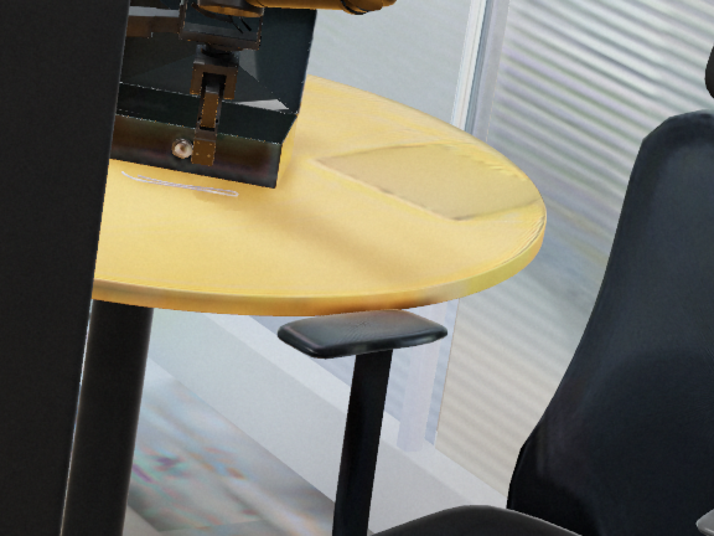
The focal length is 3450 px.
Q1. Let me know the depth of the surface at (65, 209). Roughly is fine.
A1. 3.5 meters

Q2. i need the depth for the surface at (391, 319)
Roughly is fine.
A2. 4.0 meters

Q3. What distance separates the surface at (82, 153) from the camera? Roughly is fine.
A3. 3.4 meters

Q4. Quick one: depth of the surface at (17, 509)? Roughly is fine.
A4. 3.6 meters

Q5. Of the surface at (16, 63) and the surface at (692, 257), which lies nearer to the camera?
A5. The surface at (16, 63)

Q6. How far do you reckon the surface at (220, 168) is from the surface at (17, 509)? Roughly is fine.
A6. 0.8 meters

